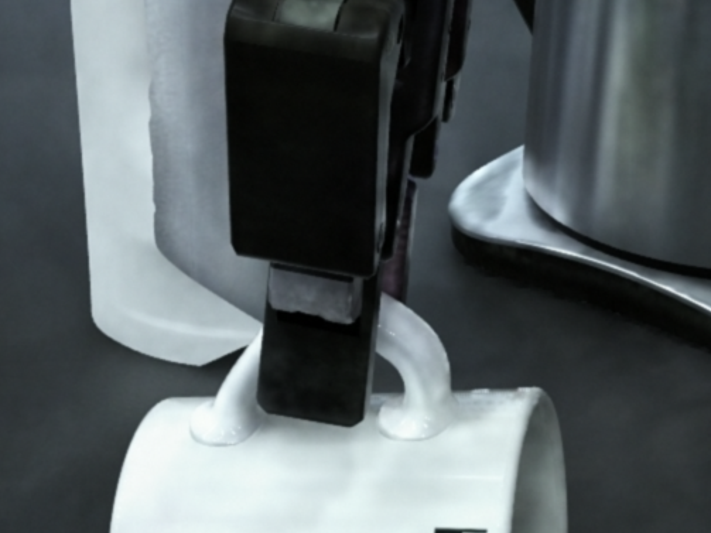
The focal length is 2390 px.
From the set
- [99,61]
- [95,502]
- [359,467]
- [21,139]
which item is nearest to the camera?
[359,467]

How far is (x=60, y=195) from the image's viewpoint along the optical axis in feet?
2.709

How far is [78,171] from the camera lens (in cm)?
84.5

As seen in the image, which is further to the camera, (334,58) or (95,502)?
(95,502)

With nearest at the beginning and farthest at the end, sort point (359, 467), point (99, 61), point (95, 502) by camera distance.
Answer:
point (359, 467) < point (95, 502) < point (99, 61)

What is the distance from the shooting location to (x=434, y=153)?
1.620 feet

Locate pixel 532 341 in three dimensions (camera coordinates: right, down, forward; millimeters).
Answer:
(53, 22, 717)

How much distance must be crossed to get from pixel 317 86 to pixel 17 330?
1.136 feet

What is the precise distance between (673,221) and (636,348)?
39mm

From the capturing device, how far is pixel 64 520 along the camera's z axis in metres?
0.628

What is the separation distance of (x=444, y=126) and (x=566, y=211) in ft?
0.485

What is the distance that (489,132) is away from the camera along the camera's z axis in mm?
870

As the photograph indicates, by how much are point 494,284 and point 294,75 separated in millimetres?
357

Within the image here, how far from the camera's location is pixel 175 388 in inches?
27.35

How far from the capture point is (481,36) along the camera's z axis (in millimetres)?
964

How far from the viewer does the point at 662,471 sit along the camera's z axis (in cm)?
64.5

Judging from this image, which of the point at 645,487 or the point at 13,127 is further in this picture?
the point at 13,127

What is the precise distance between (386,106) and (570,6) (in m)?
0.312

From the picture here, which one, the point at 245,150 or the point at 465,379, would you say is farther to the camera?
the point at 465,379

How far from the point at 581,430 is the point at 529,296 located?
0.087 m

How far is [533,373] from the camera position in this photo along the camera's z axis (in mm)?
698

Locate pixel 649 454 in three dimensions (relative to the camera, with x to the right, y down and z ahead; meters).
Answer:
(0.080, 0.051, 0.653)

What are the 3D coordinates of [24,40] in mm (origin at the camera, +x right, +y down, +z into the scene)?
(-134, -92, 972)
